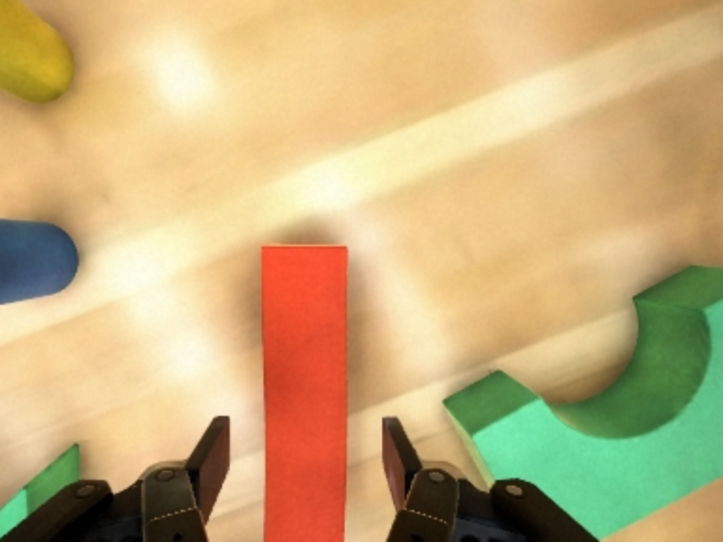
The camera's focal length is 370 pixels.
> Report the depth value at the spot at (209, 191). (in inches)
7.2
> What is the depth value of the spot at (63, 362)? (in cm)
17.8
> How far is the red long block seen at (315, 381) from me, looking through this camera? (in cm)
15.9
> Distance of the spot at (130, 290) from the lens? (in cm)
18.0
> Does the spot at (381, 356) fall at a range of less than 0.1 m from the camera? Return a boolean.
false
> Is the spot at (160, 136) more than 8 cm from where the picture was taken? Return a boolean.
true
